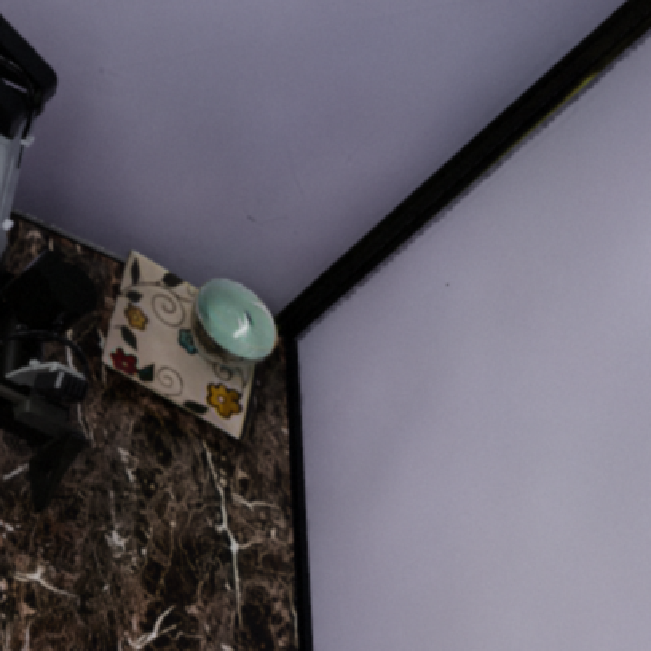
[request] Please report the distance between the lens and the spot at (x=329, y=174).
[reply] 1.8 m
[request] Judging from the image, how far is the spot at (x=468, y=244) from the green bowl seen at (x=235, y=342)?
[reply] 0.3 m
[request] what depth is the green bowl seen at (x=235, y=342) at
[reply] 1.9 m
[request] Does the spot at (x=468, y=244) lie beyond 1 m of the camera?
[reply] Yes
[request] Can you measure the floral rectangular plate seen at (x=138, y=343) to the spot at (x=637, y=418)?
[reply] 0.6 m
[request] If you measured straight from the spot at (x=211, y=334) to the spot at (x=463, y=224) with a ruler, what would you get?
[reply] 0.3 m
